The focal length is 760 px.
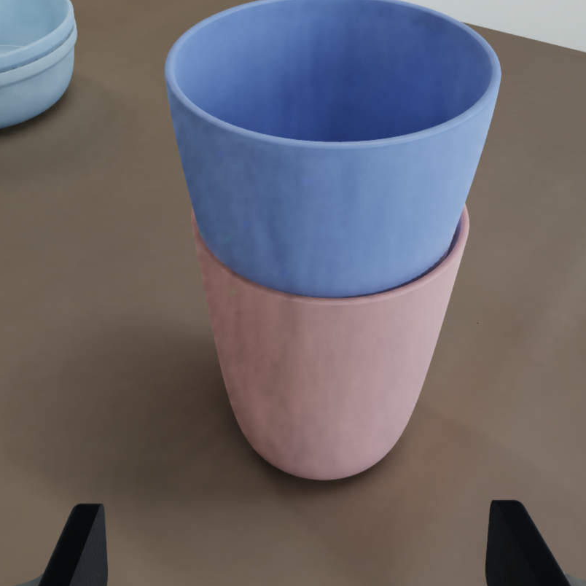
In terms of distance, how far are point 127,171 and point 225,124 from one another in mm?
255

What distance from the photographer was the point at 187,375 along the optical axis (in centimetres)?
30.2

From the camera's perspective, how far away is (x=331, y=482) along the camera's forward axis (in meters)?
0.27

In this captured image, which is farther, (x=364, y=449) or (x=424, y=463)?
(x=424, y=463)

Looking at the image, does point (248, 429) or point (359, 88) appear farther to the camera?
point (248, 429)

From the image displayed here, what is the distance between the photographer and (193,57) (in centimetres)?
20.3

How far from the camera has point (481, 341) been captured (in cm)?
31.6

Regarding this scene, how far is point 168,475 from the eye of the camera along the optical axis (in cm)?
26.9

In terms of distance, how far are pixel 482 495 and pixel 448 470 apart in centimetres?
1.4

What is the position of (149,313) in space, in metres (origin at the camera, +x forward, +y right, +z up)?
(0.328, -0.062, -0.009)

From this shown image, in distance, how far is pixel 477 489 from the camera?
10.30 inches

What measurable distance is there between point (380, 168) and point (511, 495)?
5.76 inches

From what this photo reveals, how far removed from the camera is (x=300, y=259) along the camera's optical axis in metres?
0.18

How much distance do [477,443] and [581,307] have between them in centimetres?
9.0

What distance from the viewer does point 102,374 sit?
30.2 centimetres

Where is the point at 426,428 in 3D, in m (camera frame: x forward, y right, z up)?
(0.283, 0.049, -0.049)

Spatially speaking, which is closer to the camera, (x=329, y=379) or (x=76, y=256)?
(x=329, y=379)
